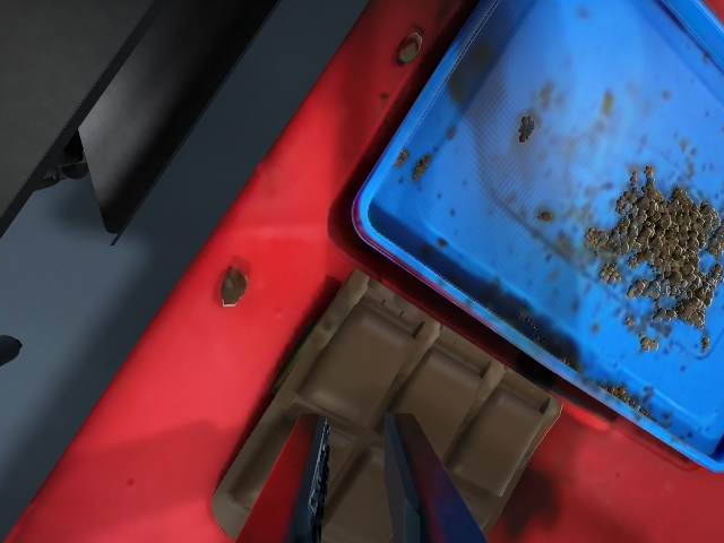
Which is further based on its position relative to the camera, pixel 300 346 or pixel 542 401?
pixel 542 401

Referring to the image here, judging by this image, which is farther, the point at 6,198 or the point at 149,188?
the point at 149,188

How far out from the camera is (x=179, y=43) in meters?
0.302

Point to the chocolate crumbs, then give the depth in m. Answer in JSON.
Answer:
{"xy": [673, 249], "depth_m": 0.190}

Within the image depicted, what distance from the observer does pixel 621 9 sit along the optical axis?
17.7 cm

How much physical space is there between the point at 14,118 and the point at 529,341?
0.715ft

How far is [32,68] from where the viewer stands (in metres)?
0.154

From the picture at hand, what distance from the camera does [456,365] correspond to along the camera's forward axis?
0.529 feet

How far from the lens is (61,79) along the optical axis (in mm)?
157

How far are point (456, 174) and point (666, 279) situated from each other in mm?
112

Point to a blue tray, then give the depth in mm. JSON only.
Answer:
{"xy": [529, 79], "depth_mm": 169}

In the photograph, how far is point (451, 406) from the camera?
0.532 feet

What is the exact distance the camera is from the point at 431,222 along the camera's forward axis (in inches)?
6.42

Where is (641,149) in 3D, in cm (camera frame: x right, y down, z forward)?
(12.3, -5.3, 18.5)

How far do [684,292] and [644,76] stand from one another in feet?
0.323

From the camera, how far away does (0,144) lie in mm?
153

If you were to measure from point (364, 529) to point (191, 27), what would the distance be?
0.339 meters

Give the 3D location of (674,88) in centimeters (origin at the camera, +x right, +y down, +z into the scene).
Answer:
(13.8, -8.1, 18.7)

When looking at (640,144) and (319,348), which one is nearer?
(319,348)
